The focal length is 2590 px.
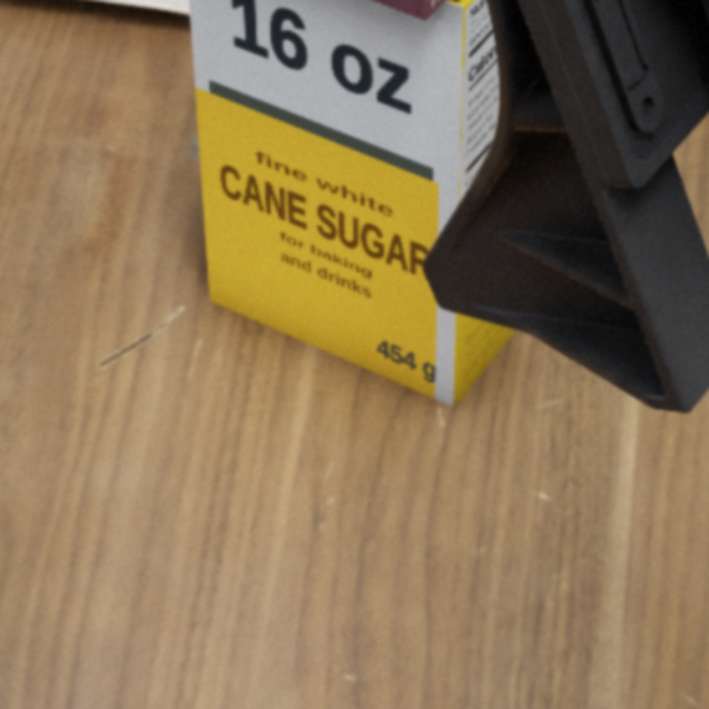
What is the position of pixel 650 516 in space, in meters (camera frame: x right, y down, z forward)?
(0.092, 0.051, 0.809)

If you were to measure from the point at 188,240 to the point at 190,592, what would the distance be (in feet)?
0.518

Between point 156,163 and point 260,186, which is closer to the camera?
point 260,186

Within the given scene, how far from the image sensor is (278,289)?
854 mm

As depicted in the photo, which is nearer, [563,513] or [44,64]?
[563,513]

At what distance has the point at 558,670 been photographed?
768 millimetres

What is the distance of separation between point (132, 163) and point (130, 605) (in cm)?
20.4

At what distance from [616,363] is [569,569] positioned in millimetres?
301

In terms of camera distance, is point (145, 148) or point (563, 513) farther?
point (145, 148)

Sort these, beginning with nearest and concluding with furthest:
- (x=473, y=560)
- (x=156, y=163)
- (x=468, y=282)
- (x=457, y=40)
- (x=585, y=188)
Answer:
(x=585, y=188)
(x=468, y=282)
(x=457, y=40)
(x=473, y=560)
(x=156, y=163)

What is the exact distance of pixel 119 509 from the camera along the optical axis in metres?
0.814

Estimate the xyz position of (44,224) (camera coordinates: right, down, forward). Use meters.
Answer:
(-0.109, -0.046, 0.907)

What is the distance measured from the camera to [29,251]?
89.7 cm

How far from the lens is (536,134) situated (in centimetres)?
48.9

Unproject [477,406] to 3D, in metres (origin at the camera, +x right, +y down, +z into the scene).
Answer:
(0.040, 0.017, 0.843)

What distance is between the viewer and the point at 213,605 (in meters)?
0.786

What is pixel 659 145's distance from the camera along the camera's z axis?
45.9 centimetres

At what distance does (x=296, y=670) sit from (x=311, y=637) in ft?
0.042

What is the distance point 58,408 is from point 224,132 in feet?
0.352

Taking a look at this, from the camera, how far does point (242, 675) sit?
2.517 feet

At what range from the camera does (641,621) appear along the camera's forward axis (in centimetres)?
78.0

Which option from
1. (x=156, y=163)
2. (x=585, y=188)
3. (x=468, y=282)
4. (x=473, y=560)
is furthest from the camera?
(x=156, y=163)

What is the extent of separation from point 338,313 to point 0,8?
232 millimetres
